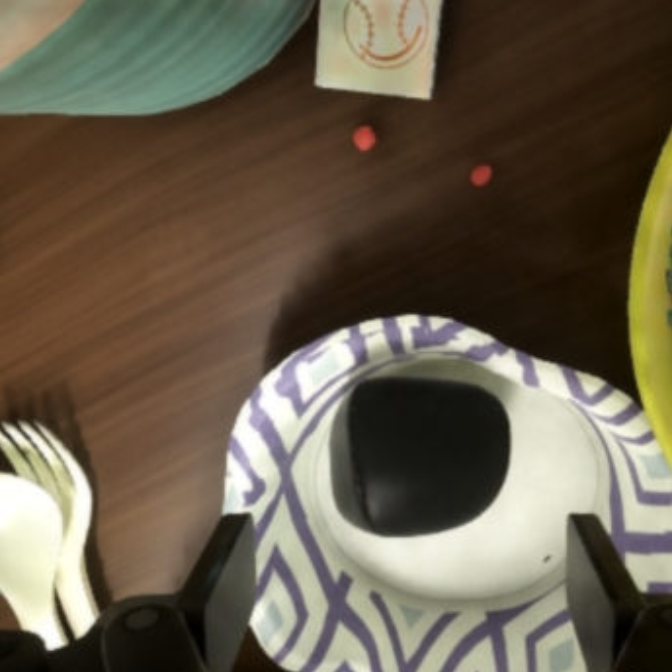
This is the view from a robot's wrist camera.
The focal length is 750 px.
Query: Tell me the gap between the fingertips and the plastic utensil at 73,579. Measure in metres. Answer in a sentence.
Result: The gap from the gripper tips to the plastic utensil at 73,579 is around 0.163 m.
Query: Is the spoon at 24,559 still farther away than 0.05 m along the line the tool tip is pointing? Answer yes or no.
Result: yes
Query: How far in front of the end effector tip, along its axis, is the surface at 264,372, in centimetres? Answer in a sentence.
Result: Measured along the approach axis, the fingertips are short of the surface at 264,372 by 9.2 cm.
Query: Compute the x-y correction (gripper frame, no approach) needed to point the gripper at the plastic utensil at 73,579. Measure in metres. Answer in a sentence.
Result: Aligning the claw with the plastic utensil at 73,579 in the tool frame takes 0.122 m left and 0.063 m down.
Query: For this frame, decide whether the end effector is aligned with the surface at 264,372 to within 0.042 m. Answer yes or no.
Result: no
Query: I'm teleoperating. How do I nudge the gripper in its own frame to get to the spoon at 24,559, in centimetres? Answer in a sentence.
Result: In the gripper's own frame, the offset from the fingertips to the spoon at 24,559 is 13.9 cm left, 5.5 cm down and 9.0 cm forward.
